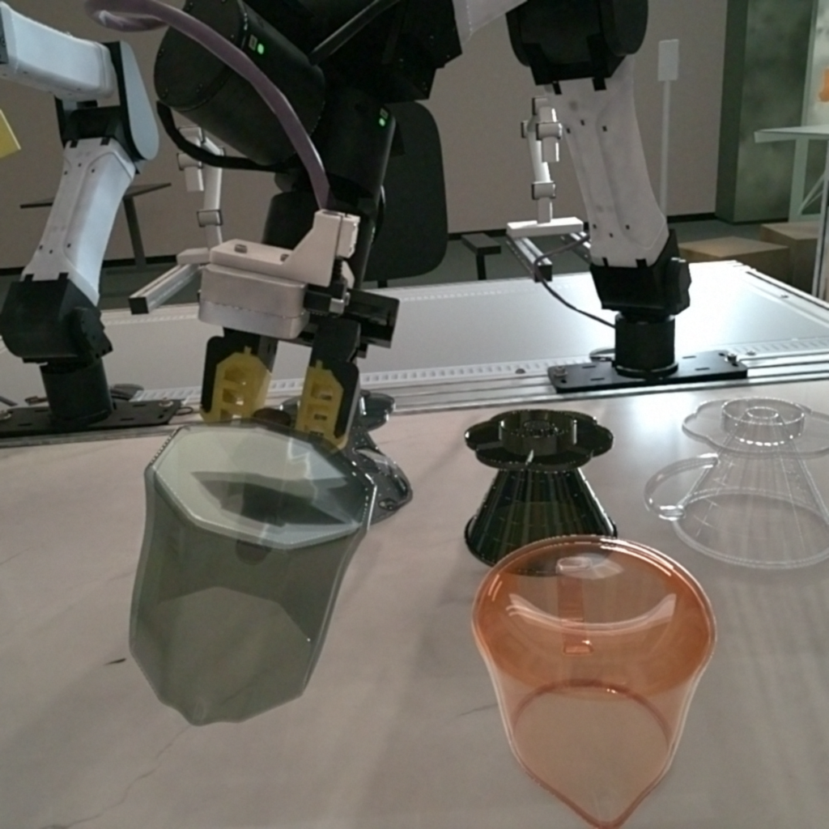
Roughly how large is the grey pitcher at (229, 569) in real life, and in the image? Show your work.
True size ≈ 14.6 cm
Opposite edges: (177, 710), (288, 414)
Apparent size = √((288 - 177)² + (710 - 414)²) = 316 px
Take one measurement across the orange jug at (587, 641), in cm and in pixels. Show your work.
True size ≈ 11.4 cm
Opposite edges: (534, 781), (626, 540)
Apparent size = √((626 - 534)² + (781 - 540)²) = 258 px
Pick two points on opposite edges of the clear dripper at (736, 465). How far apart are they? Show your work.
True size ≈ 11.1 cm
Opposite edges: (736, 399), (736, 564)
Apparent size = 564 - 399 = 165 px
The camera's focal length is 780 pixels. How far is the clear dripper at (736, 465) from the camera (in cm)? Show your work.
Distance from the camera = focal length × true size / apparent size = 780 × 11.1 / 165 = 52.5 cm
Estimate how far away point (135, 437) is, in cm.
80.9
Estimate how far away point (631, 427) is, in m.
0.714
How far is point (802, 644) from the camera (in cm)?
42.1
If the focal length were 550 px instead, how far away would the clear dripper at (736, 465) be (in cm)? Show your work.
Distance from the camera = focal length × true size / apparent size = 550 × 11.1 / 165 = 37.0 cm
